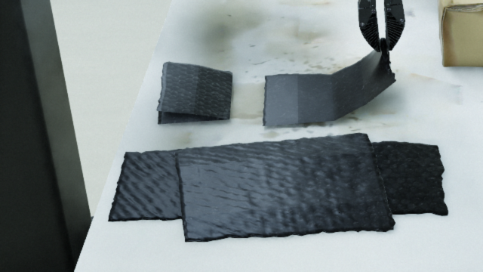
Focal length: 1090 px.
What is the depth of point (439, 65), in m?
1.66
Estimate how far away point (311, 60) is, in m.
1.71
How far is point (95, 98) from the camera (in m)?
3.13
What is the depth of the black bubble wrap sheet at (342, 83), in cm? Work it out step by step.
True size ≈ 19.4 cm
Endpoints: (262, 110), (390, 68)
Size in the image = √((390 − 262)² + (110 − 68)²) = 135 px
Depth = focal length × true size / size in the image = 1090 × 19.4 / 135 = 156.6 cm
